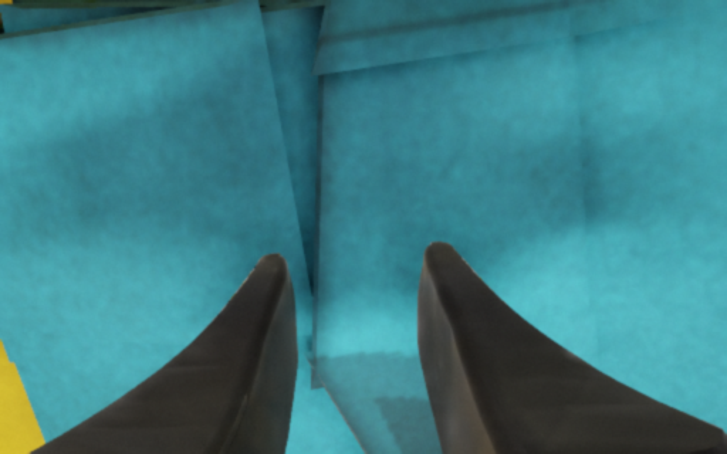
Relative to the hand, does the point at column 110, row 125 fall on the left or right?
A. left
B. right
A
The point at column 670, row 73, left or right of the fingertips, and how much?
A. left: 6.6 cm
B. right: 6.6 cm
B
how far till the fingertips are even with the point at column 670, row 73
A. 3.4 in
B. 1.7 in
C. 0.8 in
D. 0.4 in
C
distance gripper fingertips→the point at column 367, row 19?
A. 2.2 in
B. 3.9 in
A
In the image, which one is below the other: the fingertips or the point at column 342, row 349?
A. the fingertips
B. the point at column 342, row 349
B
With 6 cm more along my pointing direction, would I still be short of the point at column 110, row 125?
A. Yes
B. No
B
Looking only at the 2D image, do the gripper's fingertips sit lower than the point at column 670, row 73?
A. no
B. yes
B
